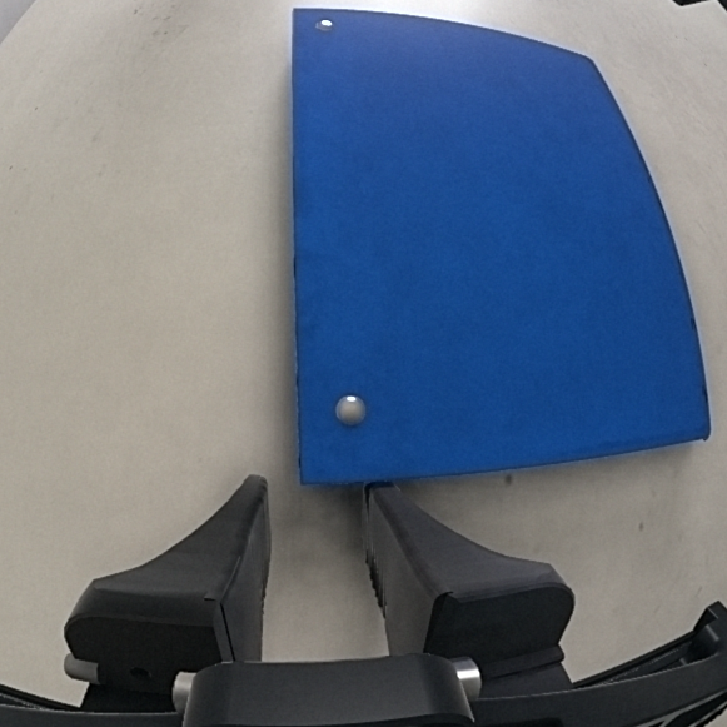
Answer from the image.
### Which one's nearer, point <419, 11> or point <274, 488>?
point <274, 488>

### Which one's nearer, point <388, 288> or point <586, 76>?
point <388, 288>

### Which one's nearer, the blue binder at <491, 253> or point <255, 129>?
the blue binder at <491, 253>

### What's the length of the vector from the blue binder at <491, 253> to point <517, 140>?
5.3 centimeters

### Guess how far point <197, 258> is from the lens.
13.4 centimeters

